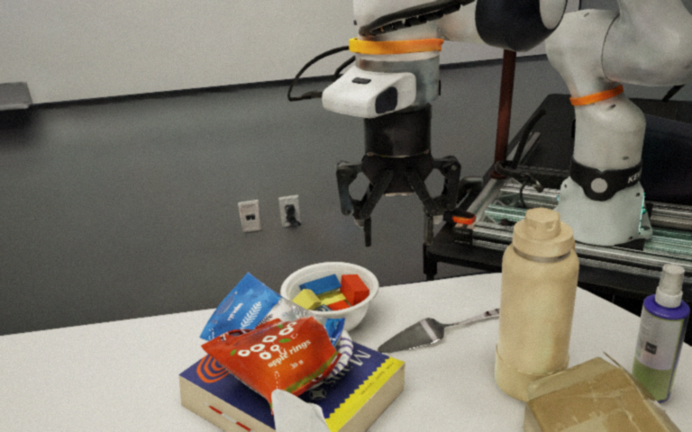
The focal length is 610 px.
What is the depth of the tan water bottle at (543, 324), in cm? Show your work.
True span ≈ 8.8 cm
Opposite edges: (499, 320), (572, 327)
Span in the image = √((572 - 499)² + (327 - 320)²) = 73 px
Depth = focal length × true span / span in the image = 610 × 8.8 / 73 = 73.5 cm
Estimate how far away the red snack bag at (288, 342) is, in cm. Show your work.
True span ≈ 12.0 cm
Opposite edges: (238, 378), (319, 322)
Span in the image = √((319 - 238)² + (378 - 322)²) = 98 px
Depth = focal length × true span / span in the image = 610 × 12.0 / 98 = 74.7 cm
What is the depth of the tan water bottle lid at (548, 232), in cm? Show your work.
True span ≈ 6.9 cm
Opposite edges: (512, 232), (572, 232)
Span in the image = 572 - 512 = 60 px
Depth = focal length × true span / span in the image = 610 × 6.9 / 60 = 70.2 cm
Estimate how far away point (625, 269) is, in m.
1.053
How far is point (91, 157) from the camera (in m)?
1.971
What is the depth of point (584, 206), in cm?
107.3
